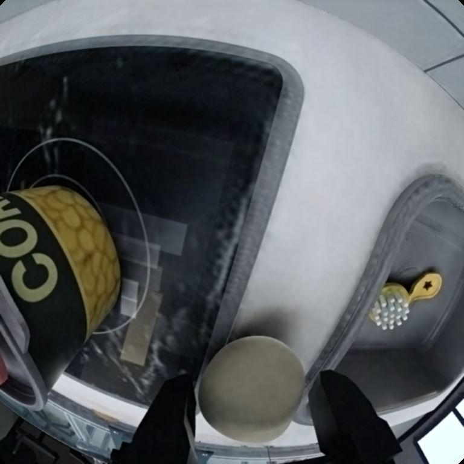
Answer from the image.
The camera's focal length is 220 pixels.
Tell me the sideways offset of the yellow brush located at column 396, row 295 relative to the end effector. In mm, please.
right 123 millimetres
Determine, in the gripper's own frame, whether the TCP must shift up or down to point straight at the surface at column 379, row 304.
down
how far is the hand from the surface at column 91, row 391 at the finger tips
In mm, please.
121 millimetres
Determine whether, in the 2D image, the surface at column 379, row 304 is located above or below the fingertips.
above
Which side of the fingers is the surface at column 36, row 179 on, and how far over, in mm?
left 94 millimetres
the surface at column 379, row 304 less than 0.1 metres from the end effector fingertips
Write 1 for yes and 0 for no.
0
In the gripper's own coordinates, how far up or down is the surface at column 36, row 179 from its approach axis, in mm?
up 91 millimetres
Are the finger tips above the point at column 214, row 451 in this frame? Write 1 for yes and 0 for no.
1
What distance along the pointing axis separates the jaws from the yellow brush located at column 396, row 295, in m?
0.062 metres
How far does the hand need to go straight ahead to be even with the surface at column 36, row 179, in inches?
0.4 inches
